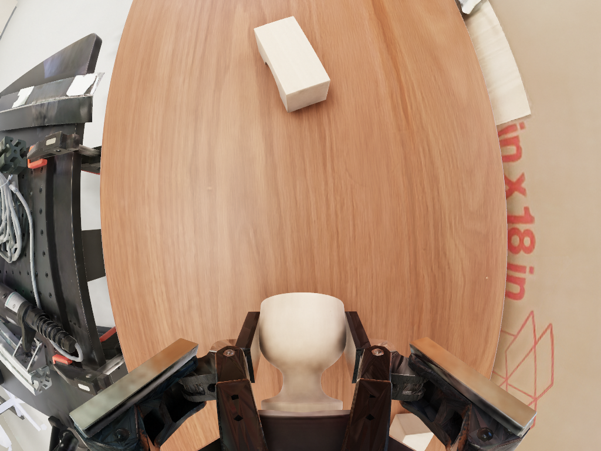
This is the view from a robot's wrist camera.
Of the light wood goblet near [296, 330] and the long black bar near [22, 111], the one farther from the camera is the long black bar.
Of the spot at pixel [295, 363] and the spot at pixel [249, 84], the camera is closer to the spot at pixel [295, 363].
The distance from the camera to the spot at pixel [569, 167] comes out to 12.2 centimetres.
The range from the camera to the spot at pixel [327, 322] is 11.8 centimetres.
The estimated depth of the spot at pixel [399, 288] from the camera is 17.7 centimetres.
